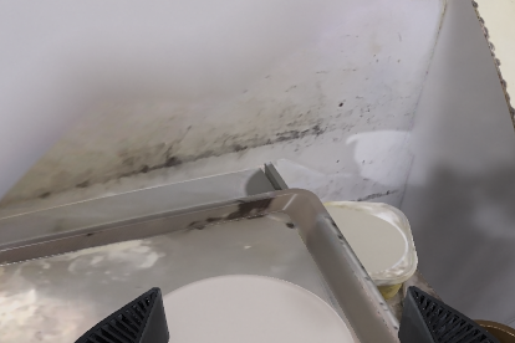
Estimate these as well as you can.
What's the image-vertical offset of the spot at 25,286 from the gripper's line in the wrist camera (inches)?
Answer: 6.8 inches down in the wrist view.
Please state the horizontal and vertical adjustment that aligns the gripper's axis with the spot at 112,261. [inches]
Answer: It's 8.1 inches left and 6.3 inches down.
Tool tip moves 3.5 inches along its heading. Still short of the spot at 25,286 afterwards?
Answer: yes
